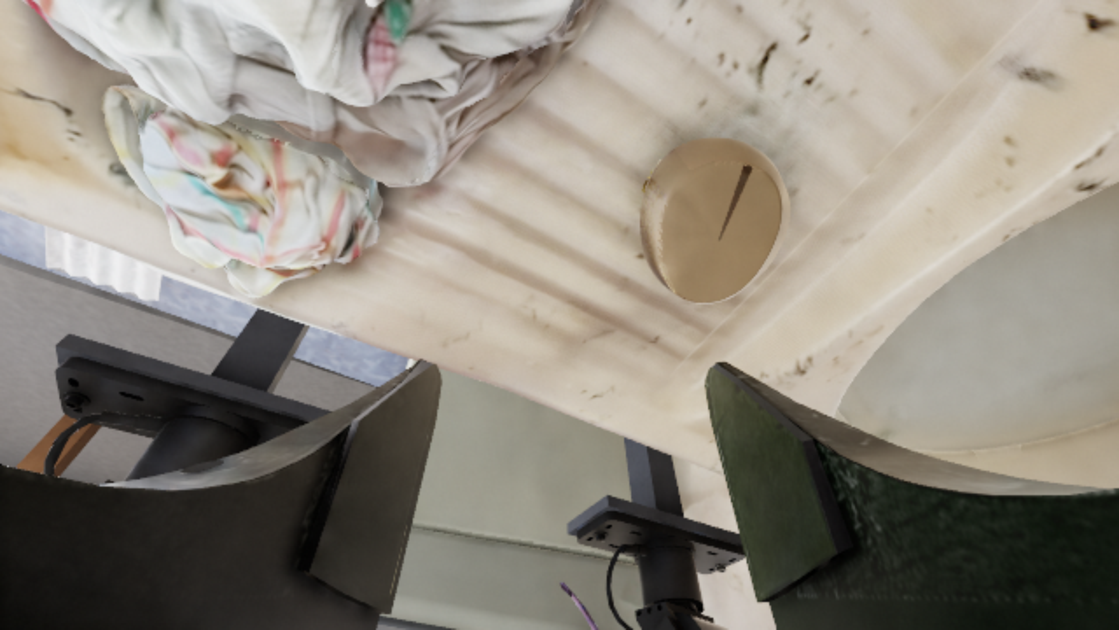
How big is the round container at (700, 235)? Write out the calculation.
Real size ≈ 9.2 cm
Edge pixels: (715, 138), (715, 302)
Apparent size = 302 - 138 = 164 px
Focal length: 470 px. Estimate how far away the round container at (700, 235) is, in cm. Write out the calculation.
Depth = focal length × real size / apparent size = 470 × 9.2 / 164 = 26.4 cm
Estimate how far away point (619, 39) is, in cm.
24.0
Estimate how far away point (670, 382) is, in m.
0.398
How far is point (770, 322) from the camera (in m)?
0.365
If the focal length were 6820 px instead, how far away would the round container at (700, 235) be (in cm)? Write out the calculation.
Depth = focal length × real size / apparent size = 6820 × 9.2 / 164 = 382.6 cm
